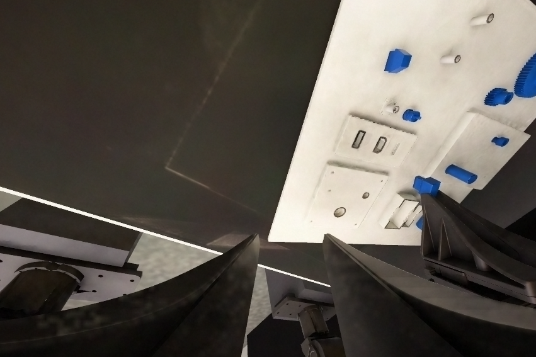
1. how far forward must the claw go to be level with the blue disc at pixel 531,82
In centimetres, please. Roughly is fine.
23 cm
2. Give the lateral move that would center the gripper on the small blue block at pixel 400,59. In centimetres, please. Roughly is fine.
11 cm to the right
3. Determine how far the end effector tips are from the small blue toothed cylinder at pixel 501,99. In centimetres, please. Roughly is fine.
35 cm
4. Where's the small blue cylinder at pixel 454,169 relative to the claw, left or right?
Right
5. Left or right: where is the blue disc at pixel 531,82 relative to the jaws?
Right
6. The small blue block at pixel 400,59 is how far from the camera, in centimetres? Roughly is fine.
19 cm
